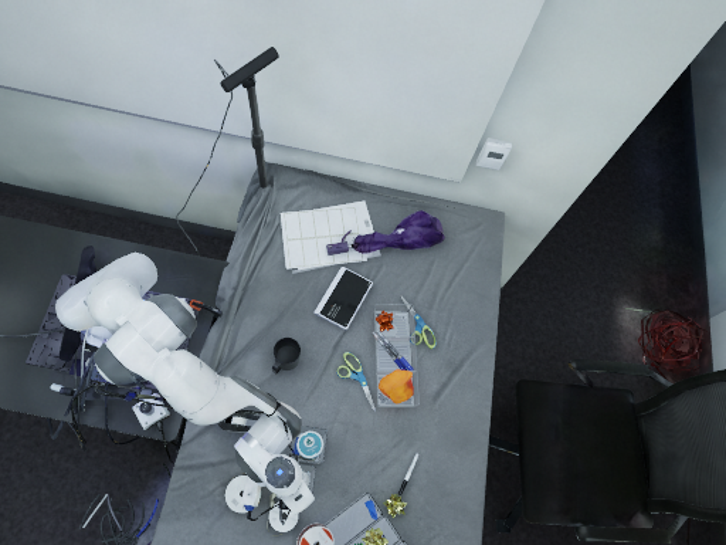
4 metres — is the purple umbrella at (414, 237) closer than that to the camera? Yes
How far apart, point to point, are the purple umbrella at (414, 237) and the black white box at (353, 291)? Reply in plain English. Measured in 3D, the distance from the purple umbrella at (414, 237) to the black white box at (353, 291) is 0.28 metres.
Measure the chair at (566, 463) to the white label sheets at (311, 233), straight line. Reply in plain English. The actual distance between the chair at (566, 463) and the white label sheets at (311, 233) is close to 1.22 metres.
